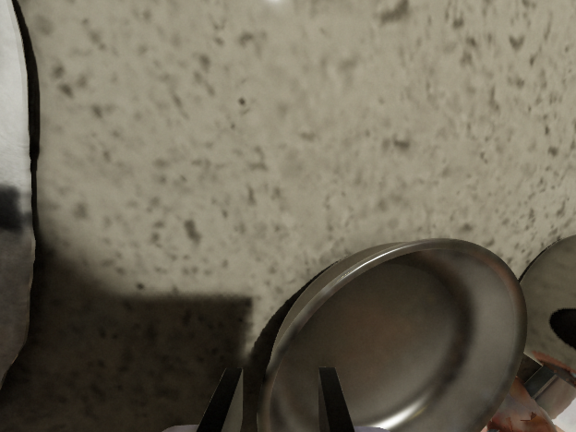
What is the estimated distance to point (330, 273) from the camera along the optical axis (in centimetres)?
9.9

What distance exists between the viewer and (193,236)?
0.310ft

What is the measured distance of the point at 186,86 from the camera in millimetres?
83

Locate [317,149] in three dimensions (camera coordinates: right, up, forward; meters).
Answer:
(0.012, 0.027, 0.098)

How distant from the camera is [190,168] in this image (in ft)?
0.291

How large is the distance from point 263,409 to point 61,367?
0.262 ft

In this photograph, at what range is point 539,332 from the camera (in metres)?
0.135

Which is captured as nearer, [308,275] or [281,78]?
[281,78]

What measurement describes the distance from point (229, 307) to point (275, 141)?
0.073 metres

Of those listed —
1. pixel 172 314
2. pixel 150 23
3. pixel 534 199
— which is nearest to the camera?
pixel 150 23

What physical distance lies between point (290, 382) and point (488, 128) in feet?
0.522

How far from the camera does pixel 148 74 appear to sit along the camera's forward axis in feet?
0.260

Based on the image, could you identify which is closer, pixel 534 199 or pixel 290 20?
pixel 290 20

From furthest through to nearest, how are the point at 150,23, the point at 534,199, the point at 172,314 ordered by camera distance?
the point at 534,199
the point at 172,314
the point at 150,23

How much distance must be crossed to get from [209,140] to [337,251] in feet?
0.236

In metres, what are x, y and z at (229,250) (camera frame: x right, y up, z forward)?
(-0.024, -0.014, 0.099)

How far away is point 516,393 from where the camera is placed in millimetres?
164

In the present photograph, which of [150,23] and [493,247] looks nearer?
[150,23]

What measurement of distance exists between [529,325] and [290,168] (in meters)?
0.168

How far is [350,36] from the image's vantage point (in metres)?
0.092

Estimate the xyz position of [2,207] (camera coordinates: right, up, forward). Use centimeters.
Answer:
(-8.7, 0.3, 7.4)

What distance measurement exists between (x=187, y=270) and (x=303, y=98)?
81 millimetres

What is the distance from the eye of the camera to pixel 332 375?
0.091 m
